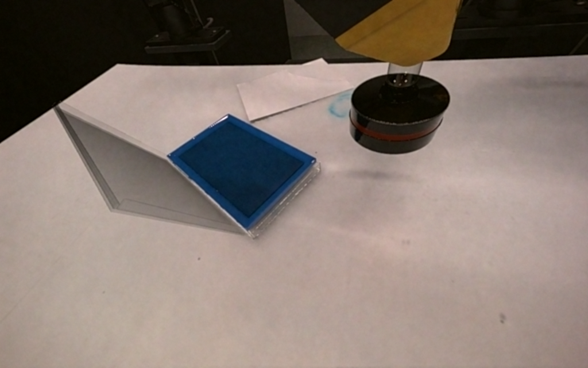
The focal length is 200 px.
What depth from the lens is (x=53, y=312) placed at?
14.6cm

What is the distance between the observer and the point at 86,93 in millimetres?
363

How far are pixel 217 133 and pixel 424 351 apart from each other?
0.24 metres

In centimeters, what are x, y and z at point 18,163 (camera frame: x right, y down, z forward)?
(-36.9, -2.8, 26.6)

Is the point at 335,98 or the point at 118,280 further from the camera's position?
the point at 335,98

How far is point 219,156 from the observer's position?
0.20m

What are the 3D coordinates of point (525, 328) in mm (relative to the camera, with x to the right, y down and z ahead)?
(122, 76, 105)

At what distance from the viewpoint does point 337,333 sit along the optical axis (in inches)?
4.53

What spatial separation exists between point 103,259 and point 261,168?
0.15 metres

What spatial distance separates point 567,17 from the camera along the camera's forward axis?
27.2 centimetres

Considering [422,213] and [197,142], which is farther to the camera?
[197,142]

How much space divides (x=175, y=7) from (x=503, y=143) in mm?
607

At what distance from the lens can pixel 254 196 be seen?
16.2 centimetres

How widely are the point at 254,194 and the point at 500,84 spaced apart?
11.55 inches

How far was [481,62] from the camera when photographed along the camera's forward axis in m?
0.25

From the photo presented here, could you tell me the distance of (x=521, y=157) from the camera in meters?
0.17

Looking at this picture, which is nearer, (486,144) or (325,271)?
(325,271)
